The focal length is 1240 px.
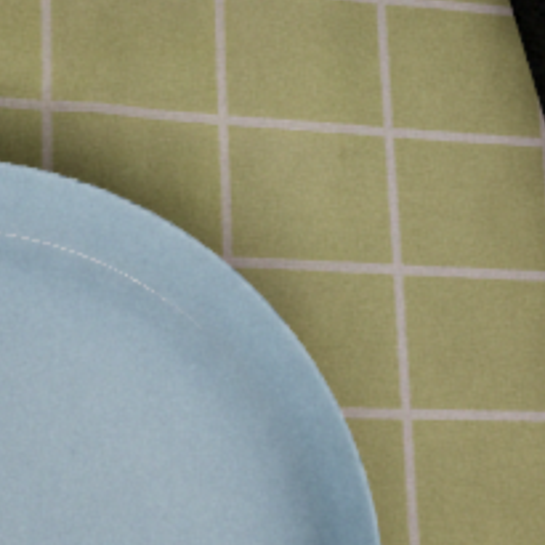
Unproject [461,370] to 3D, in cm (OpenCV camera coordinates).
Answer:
(5.1, 2.7, 33.5)

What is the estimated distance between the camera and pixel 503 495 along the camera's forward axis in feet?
1.08

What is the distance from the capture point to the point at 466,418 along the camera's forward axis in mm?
332

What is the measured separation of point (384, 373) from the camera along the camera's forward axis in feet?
1.08

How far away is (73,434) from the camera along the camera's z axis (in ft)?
0.92

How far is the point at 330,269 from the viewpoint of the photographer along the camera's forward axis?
332mm

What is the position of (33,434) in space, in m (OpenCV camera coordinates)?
(-0.054, 0.037, 0.276)

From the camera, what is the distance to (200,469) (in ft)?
0.94

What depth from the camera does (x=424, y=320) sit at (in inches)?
13.24

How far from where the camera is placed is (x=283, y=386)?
0.949 ft

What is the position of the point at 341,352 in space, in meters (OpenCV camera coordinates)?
(0.018, 0.021, 0.327)

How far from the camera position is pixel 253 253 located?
328 millimetres
